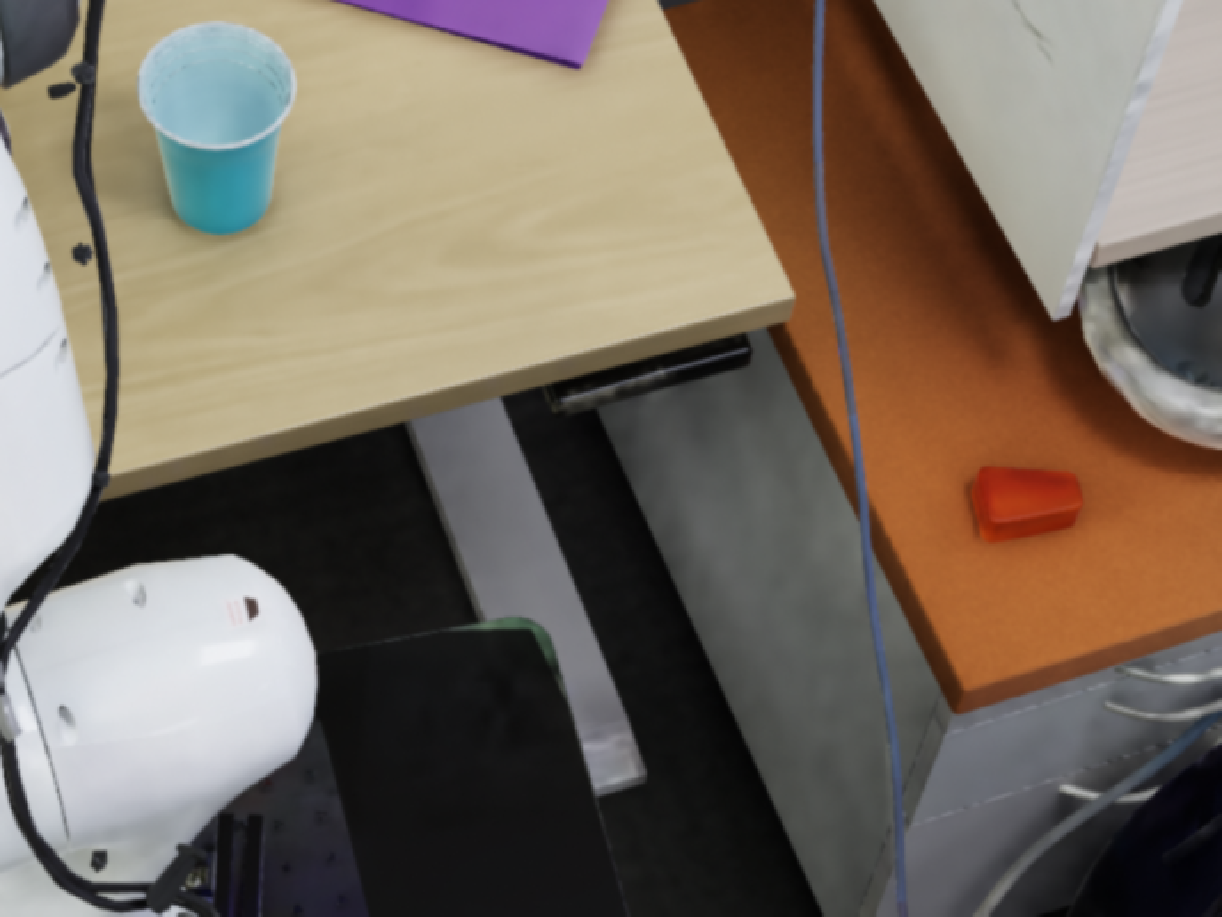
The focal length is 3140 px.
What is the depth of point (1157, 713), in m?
2.15
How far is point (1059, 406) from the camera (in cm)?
217.0
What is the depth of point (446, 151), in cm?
202.0
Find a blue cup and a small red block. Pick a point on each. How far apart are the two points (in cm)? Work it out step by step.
Blue cup: pixel (235, 71), depth: about 195.5 cm
Small red block: pixel (1031, 507), depth: about 209.1 cm
Difference in the image plane: about 59.7 cm
Depth difference = 209.1 - 195.5 = 13.6 cm
Straight-line distance = sqrt(difference in the image plane^2 + depth difference^2) = sqrt(59.7^2 + 13.6^2) = 61.2 cm
